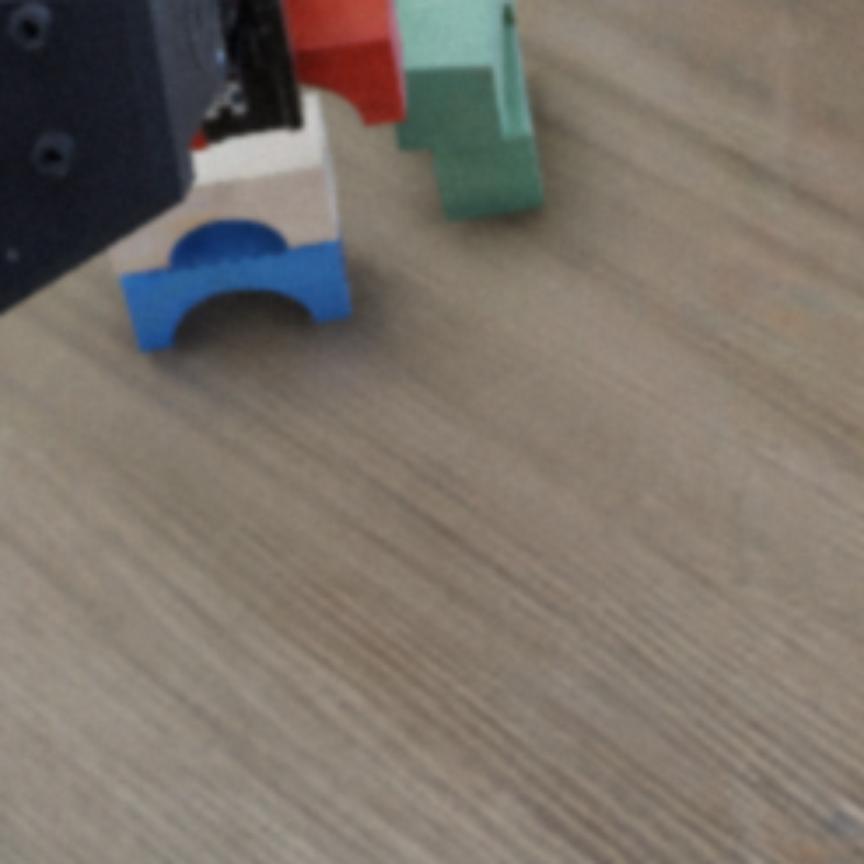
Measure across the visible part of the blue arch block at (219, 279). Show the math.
Actual size ≈ 6.0 cm
Endpoints: (126, 296), (345, 258)
Size in pixels = √((345 − 126)² + (296 − 258)²) = 222 px
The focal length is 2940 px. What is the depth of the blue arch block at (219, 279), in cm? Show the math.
Distance from the camera = focal length × actual size / size in pixels = 2940 × 6.0 / 222 = 79.5 cm
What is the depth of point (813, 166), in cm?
84.1
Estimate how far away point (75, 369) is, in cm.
81.2
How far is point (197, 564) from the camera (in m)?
0.75
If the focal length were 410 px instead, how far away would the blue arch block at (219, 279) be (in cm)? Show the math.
Distance from the camera = focal length × actual size / size in pixels = 410 × 6.0 / 222 = 11.1 cm
